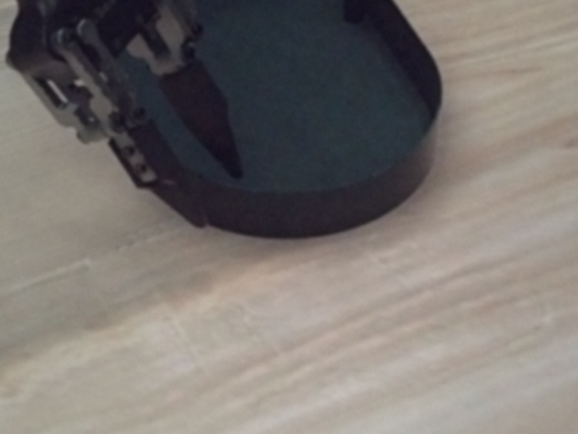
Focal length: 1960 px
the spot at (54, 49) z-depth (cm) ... 84.1
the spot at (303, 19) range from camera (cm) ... 105.2
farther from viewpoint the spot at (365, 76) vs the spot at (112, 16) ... spot at (365, 76)
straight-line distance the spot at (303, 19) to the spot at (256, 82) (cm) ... 5.9
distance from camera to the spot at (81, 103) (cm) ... 88.0
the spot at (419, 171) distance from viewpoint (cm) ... 95.0
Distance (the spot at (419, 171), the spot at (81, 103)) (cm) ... 17.3
